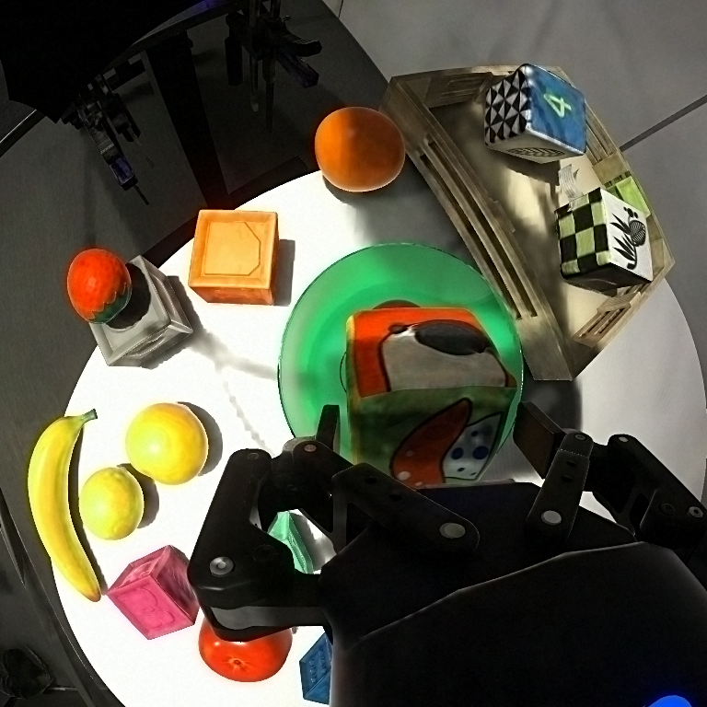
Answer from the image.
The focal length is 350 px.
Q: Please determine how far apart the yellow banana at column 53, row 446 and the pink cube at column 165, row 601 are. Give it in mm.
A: They're about 147 millimeters apart.
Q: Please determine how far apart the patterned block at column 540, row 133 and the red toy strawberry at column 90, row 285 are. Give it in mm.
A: They're about 358 millimeters apart.
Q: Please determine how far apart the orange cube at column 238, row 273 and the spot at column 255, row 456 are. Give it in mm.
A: They're about 138 millimeters apart.
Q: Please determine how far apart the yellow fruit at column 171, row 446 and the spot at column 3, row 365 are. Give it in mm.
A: They're about 1268 millimeters apart.
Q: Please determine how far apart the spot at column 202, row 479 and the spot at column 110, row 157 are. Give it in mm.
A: They're about 296 millimeters apart.
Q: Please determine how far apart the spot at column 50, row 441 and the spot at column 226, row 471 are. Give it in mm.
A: They're about 226 millimeters apart.
